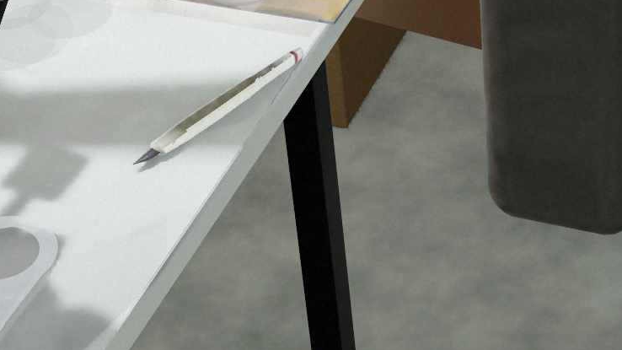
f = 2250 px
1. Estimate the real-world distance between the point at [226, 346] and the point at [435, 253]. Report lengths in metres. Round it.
about 0.3m
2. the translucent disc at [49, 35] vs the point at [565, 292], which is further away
the point at [565, 292]
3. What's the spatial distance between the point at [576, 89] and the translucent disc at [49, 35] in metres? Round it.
about 0.5m
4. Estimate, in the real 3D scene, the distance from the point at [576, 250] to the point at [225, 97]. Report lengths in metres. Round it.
about 1.0m
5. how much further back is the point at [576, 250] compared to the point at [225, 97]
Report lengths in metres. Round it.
about 1.0m
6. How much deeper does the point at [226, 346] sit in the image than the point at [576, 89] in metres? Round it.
about 1.2m
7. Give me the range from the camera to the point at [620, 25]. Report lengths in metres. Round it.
about 1.2m
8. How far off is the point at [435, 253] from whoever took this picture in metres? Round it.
about 2.5m
